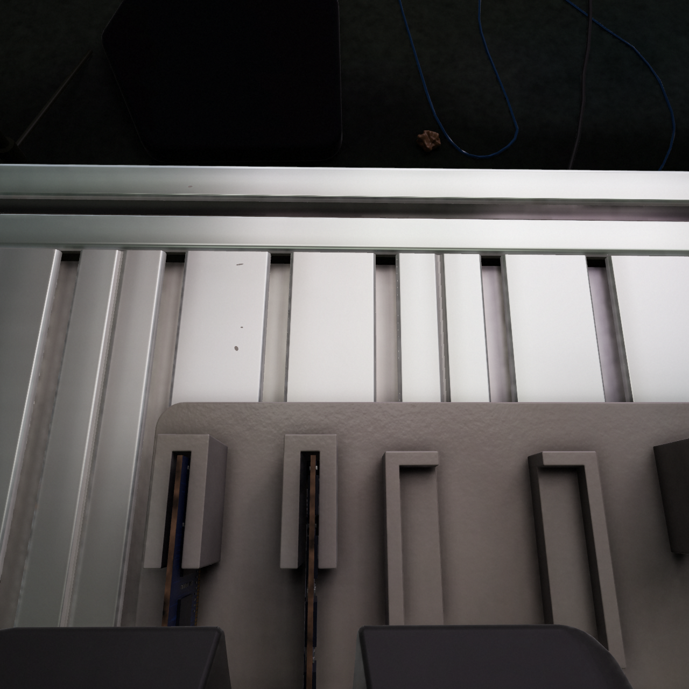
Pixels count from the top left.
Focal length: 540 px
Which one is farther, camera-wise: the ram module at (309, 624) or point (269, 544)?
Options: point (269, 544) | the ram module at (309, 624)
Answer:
point (269, 544)
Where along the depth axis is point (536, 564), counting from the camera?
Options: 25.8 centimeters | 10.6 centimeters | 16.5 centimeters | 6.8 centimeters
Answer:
16.5 centimeters
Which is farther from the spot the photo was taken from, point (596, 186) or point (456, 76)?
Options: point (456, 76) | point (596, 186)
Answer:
point (456, 76)
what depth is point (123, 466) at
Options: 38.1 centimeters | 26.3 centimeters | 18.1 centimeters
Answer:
18.1 centimeters
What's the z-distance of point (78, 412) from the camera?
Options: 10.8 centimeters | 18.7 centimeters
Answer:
18.7 centimeters
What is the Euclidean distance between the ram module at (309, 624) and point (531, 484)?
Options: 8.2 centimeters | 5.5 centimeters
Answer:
8.2 centimeters
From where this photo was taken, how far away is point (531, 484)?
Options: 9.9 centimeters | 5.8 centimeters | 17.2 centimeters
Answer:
17.2 centimeters
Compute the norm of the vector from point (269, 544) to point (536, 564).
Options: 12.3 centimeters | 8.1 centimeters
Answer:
8.1 centimeters
